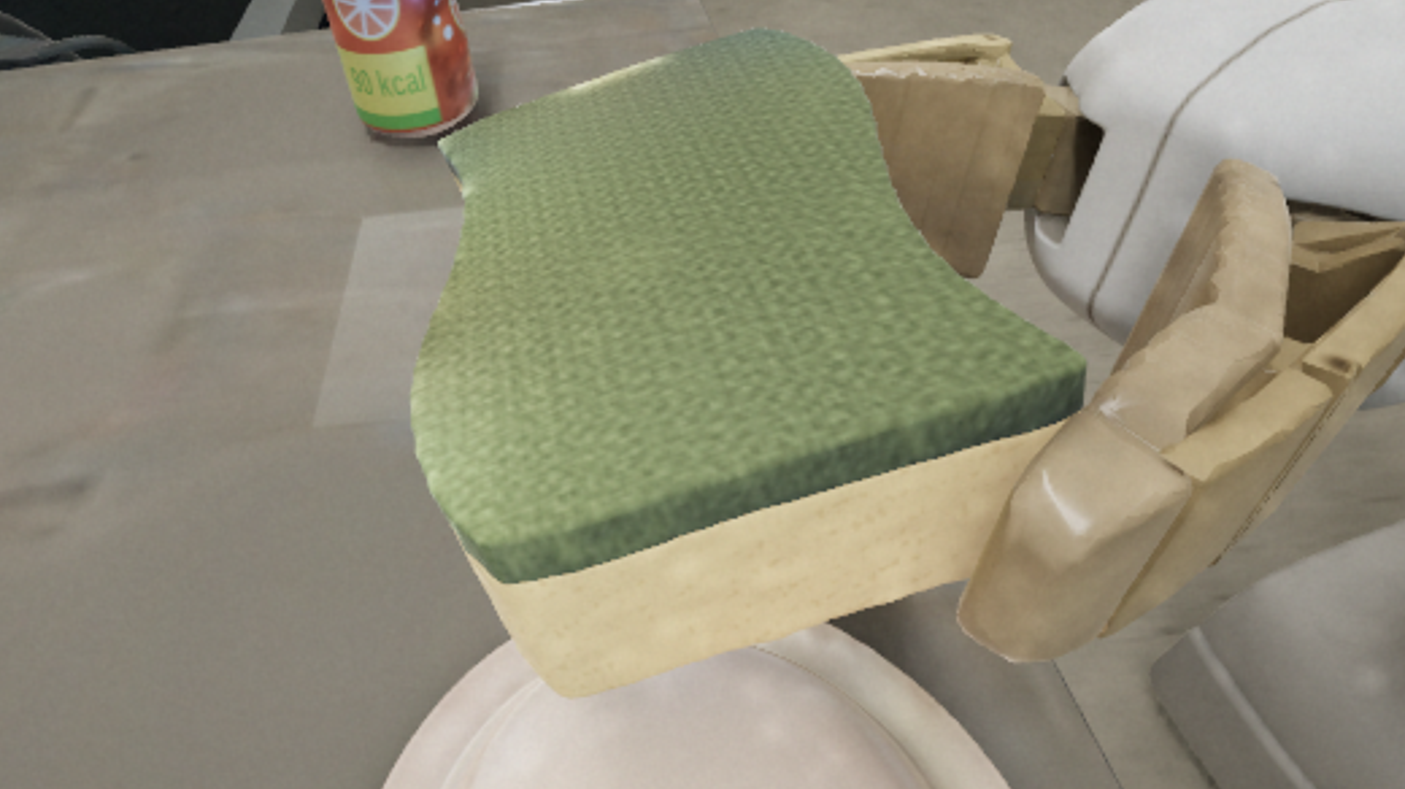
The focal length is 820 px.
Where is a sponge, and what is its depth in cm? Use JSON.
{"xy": [744, 460], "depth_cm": 9.0}
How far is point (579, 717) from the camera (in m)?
0.161
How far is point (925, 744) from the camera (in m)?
0.194
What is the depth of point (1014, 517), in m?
0.087
